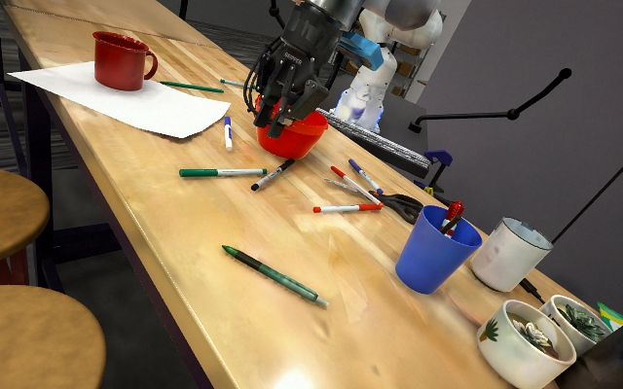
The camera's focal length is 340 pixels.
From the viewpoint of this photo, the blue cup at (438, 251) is 0.400 m away.
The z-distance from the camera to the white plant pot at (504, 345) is 0.361 m.
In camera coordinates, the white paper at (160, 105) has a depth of 0.633 m.
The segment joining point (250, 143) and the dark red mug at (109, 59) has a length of 0.280 m.
